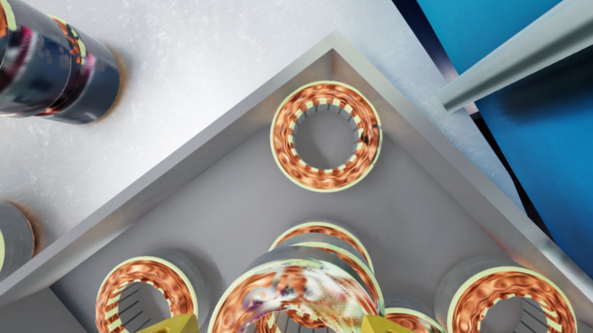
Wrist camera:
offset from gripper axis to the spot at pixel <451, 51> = right by 179 mm; up by 52 mm
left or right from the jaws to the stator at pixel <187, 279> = left
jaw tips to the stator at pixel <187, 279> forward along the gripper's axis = 168 mm
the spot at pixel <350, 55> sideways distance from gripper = right by 54 mm
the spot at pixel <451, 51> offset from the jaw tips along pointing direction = 297 mm
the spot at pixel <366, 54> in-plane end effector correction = right by 91 mm; up by 46 mm
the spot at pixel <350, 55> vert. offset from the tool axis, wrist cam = up by 57 mm
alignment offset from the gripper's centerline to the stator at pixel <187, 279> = left by 107 mm; down by 159 mm
